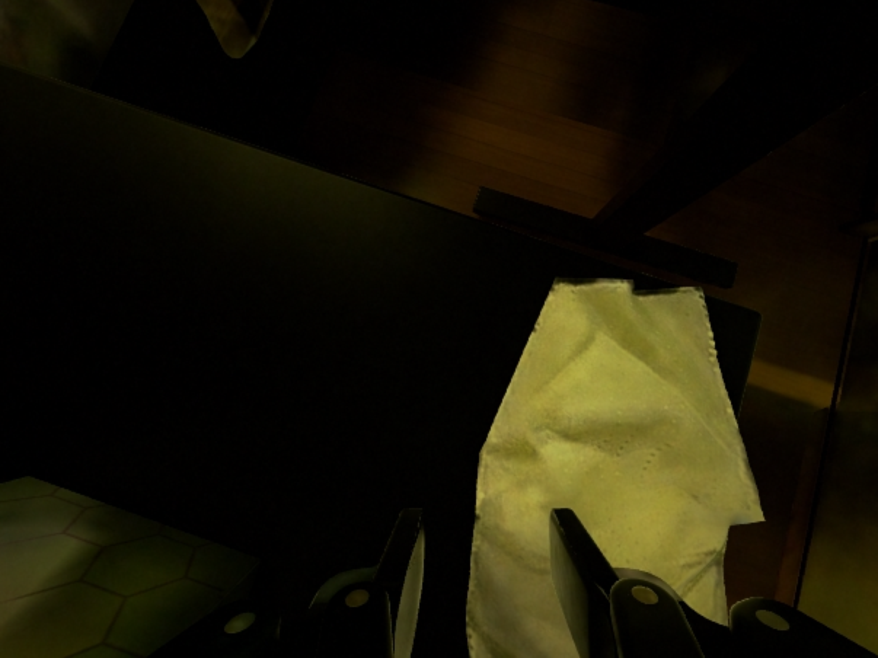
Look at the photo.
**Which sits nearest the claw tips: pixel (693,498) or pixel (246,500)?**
pixel (693,498)

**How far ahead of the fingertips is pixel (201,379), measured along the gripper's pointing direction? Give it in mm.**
around 41 mm

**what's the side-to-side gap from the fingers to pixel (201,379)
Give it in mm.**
126 mm left

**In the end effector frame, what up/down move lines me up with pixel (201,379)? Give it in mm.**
47 mm up

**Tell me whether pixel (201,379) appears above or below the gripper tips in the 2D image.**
above

